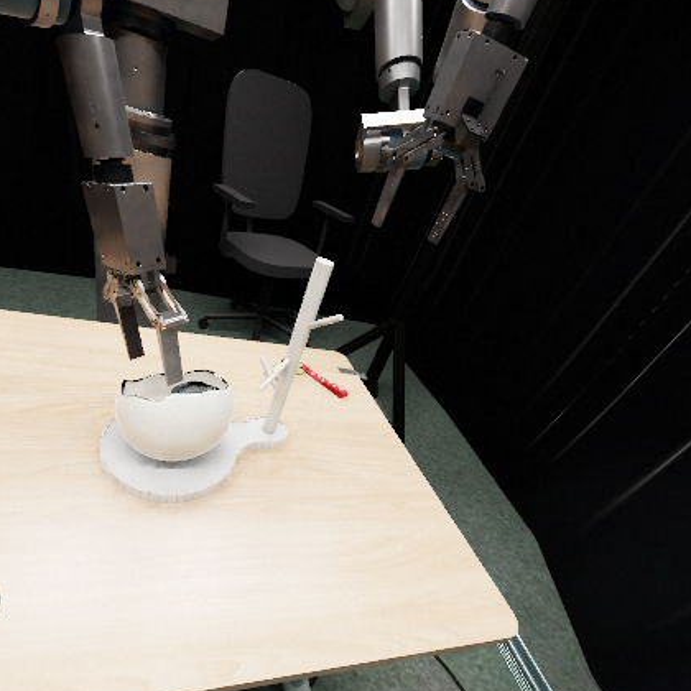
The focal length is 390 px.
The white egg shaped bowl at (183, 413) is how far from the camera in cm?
37.2 cm.
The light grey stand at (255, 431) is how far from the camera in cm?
52.1 cm.
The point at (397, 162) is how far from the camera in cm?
59.8 cm.
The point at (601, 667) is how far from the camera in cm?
107.3 cm.
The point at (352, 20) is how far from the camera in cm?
89.9 cm.
